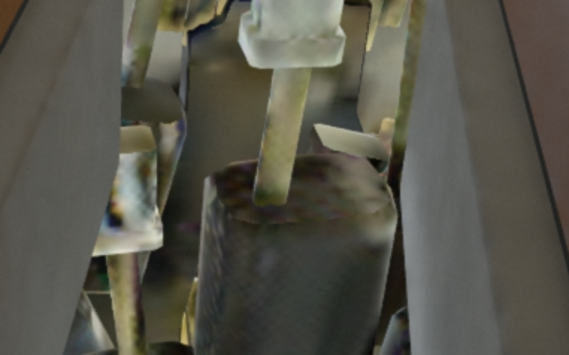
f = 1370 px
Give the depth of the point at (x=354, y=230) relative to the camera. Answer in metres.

Its depth is about 0.114 m.

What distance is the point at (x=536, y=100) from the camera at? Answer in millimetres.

63 mm, roughly.

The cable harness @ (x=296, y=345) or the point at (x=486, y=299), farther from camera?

Farther: the cable harness @ (x=296, y=345)

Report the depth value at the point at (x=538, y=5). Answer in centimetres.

About 7.3 cm.

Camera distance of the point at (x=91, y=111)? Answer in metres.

The point at (x=91, y=111) sits about 0.075 m away.

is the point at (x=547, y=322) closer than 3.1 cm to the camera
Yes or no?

No.

